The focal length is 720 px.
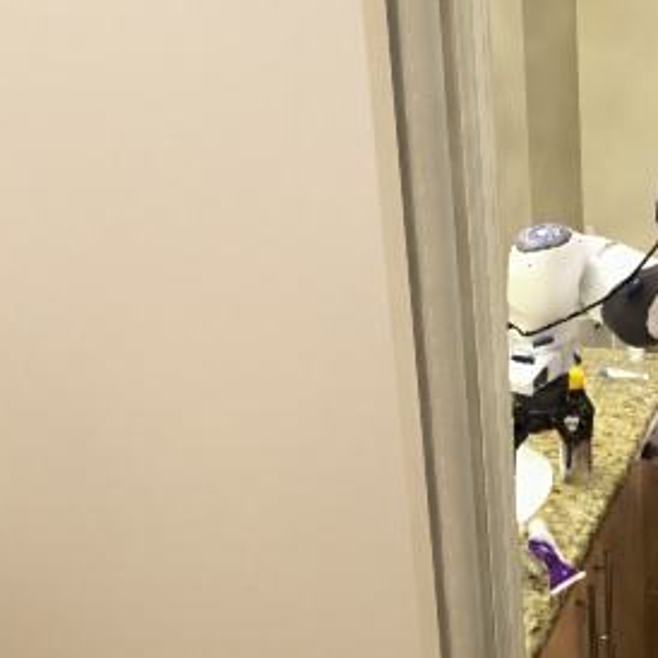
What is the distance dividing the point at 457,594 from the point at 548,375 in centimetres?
36.1

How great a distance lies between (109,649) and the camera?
2.275 feet

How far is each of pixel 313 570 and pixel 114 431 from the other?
19.3 cm

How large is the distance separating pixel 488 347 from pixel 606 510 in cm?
68.8

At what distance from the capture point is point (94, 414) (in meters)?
0.614

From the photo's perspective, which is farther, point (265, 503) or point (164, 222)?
point (265, 503)

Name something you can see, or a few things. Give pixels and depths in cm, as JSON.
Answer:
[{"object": "purple toothpaste tube", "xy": [555, 565], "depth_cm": 95.8}, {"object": "brown wooden furniture", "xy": [654, 510], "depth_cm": 161.1}]

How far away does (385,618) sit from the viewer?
1.767ft

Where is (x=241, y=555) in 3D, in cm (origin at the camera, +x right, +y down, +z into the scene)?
(-6.4, 17.2, 58.6)

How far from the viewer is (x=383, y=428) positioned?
0.490 m

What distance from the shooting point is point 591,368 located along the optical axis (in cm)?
165.7

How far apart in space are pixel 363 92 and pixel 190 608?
0.440m

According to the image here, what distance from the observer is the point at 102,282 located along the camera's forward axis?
0.568 metres

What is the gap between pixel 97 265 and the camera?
1.854 ft

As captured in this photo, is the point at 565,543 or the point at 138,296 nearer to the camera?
the point at 138,296

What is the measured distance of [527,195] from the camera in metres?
2.280

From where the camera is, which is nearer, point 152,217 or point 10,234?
point 152,217

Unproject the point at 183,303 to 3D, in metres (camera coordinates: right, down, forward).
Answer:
(-0.102, -0.020, 0.538)
